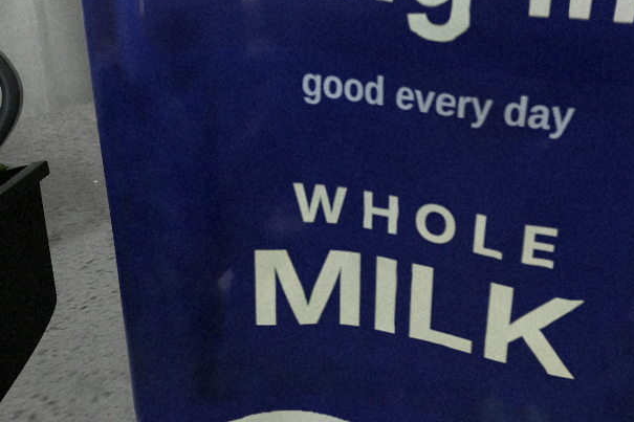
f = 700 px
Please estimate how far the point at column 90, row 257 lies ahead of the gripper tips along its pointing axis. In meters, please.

The point at column 90, row 257: 0.201m.

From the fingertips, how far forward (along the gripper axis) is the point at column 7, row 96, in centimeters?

Something like 18.9cm.

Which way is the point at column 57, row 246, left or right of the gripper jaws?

The answer is left.

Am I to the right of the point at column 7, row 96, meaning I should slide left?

yep

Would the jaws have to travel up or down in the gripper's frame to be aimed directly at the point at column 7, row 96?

It's down in the gripper's frame.

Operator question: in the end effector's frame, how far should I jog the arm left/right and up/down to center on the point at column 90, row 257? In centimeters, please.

Move the gripper 15.3cm left and 12.7cm down.

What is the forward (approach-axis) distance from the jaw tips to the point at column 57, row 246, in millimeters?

210mm.

